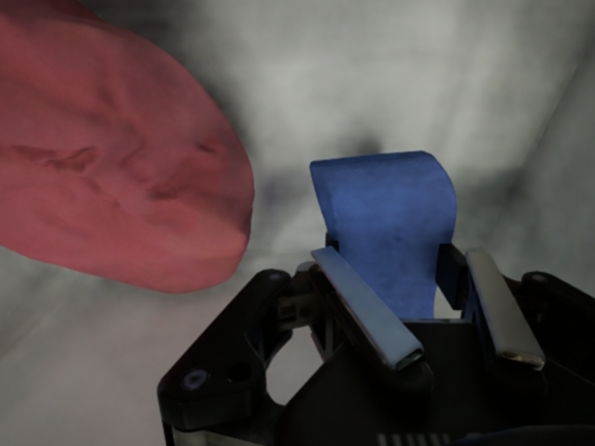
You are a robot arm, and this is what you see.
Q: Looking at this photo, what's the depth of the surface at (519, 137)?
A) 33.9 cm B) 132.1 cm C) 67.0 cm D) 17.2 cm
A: D
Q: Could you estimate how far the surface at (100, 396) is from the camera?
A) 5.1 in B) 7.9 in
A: B
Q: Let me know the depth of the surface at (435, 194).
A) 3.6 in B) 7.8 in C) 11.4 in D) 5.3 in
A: D
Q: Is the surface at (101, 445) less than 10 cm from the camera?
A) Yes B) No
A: B
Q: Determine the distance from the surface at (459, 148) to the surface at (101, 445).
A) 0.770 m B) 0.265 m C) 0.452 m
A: B
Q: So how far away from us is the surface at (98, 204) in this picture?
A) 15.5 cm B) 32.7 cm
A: A
